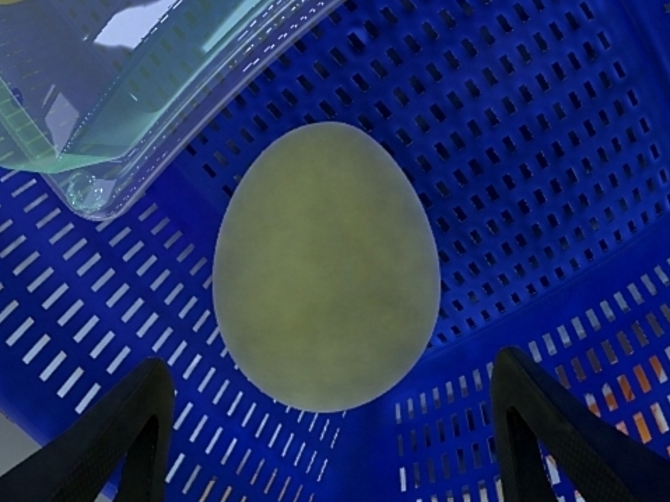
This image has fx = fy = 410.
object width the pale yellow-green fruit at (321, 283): 0.063 m.
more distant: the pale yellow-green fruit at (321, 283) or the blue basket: The blue basket.
